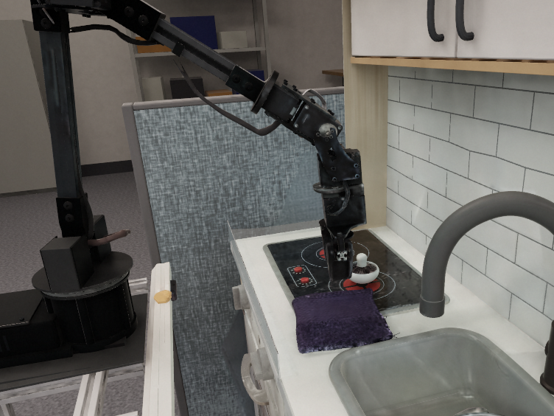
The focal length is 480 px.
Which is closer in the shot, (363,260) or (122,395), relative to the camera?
(363,260)

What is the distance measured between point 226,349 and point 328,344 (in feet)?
1.76

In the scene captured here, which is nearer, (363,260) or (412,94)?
(363,260)

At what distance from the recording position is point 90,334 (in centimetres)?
53.8

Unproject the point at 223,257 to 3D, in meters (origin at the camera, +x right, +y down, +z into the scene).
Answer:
(-0.103, 0.097, 0.944)

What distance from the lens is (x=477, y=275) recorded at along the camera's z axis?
1.940 feet

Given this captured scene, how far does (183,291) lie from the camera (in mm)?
948

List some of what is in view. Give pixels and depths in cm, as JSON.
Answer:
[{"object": "purple towel", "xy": [353, 316], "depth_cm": 55.6}]

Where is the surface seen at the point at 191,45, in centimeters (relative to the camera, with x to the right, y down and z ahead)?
(-8.2, -15.8, 48.5)

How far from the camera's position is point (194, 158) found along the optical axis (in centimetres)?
87.8

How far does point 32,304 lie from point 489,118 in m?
0.56

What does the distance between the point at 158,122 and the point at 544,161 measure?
614 millimetres

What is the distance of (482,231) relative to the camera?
0.57 metres

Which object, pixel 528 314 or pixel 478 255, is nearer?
pixel 528 314

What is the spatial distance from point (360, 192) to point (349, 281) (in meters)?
0.17

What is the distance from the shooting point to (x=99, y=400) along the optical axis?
494 mm

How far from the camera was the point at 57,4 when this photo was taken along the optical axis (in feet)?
1.43

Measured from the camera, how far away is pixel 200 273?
37.15 inches
